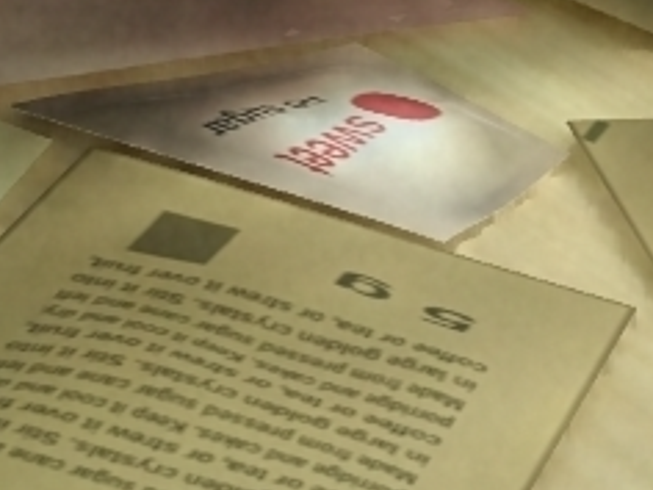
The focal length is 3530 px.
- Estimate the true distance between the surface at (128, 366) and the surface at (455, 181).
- 4.9 centimetres
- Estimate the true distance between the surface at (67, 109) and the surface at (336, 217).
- 3.0 centimetres
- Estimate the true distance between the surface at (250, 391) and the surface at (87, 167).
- 4.1 centimetres
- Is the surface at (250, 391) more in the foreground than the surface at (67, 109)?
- yes
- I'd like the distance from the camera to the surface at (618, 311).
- 30.1 centimetres
